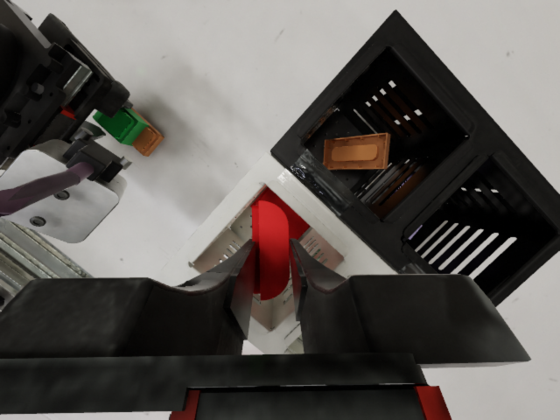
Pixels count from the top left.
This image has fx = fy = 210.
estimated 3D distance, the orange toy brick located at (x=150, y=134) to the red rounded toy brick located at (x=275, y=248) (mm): 211
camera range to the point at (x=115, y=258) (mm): 277
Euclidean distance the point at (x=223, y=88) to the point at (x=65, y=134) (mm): 165
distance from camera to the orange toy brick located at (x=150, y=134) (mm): 240
